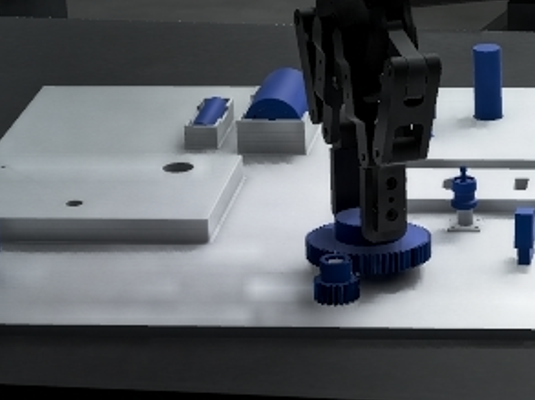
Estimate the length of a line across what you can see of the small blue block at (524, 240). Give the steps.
Real size: about 2.9 cm
Edges: (524, 208), (524, 264)
Size in the image = 264 - 208 = 56 px
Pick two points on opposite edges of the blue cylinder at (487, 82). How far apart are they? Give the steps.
Real size: about 4.4 cm
Edges: (487, 43), (487, 120)
Size in the image = 120 - 43 = 77 px
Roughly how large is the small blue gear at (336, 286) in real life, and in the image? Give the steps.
Real size: about 2.6 cm
Edges: (336, 254), (336, 305)
Size in the image = 305 - 254 = 51 px
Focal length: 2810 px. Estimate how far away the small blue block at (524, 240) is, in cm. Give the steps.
Depth = focal length * real size / size in the image = 2810 * 2.9 / 56 = 145.5 cm
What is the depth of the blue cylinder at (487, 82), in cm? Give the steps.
Depth = focal length * real size / size in the image = 2810 * 4.4 / 77 = 160.6 cm
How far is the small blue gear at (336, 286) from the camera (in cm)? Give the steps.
Depth = focal length * real size / size in the image = 2810 * 2.6 / 51 = 143.3 cm
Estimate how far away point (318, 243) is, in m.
1.396
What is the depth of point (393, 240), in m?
1.398
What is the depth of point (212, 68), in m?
1.766
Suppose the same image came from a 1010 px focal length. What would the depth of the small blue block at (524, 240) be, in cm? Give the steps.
Depth = focal length * real size / size in the image = 1010 * 2.9 / 56 = 52.3 cm
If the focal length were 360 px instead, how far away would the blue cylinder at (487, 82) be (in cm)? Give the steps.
Depth = focal length * real size / size in the image = 360 * 4.4 / 77 = 20.6 cm
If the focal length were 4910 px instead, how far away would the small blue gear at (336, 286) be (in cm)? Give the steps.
Depth = focal length * real size / size in the image = 4910 * 2.6 / 51 = 250.3 cm
